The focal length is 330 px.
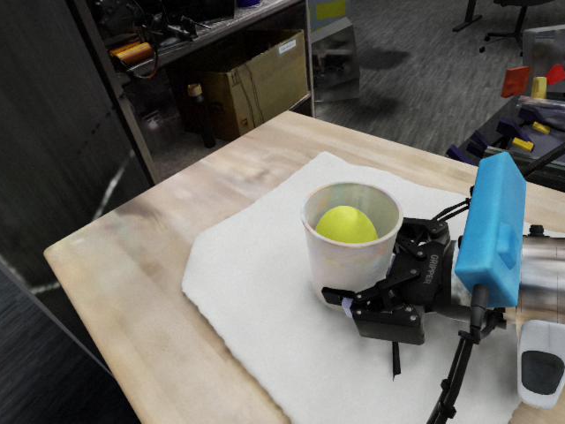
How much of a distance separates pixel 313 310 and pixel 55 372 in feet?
5.137

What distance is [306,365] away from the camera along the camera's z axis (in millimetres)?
339

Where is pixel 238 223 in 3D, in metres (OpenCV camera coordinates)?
(-0.068, 0.018, 0.510)

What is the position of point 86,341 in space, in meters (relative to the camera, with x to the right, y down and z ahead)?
(-0.550, 0.363, 0.904)

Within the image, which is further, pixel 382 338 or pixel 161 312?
pixel 161 312

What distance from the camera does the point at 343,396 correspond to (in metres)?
0.313

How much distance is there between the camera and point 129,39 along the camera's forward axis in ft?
2.722

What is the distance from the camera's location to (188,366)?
1.191 feet

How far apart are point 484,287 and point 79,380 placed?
1.660 metres

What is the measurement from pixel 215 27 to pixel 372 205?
942mm

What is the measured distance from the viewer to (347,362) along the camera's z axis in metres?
0.339

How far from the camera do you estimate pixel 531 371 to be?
0.866 feet

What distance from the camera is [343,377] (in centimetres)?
32.7

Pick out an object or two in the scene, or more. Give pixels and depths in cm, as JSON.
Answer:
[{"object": "orange-gold cylinder", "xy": [131, 56], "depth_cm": 79.8}, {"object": "dark cylinder", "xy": [196, 100], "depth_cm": 113.8}]

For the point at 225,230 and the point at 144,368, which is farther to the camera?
the point at 225,230

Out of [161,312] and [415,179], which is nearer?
[161,312]

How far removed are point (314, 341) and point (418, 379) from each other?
10.2cm

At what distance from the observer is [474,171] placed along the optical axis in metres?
0.568
